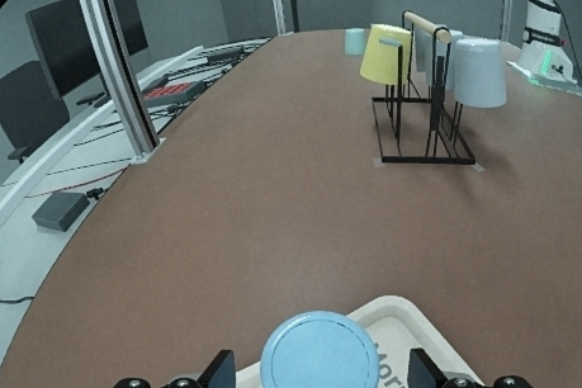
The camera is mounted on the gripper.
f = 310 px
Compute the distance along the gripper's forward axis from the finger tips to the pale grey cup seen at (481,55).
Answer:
0.142 m
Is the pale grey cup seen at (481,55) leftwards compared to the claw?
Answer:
nope
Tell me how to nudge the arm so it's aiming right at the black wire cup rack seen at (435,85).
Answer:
0.135 m right, 0.238 m up
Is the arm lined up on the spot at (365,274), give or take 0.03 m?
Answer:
nope
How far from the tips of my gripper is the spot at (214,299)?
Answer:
0.155 m
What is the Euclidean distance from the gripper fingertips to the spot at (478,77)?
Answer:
0.356 m
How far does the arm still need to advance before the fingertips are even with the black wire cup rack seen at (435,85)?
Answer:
0.170 m
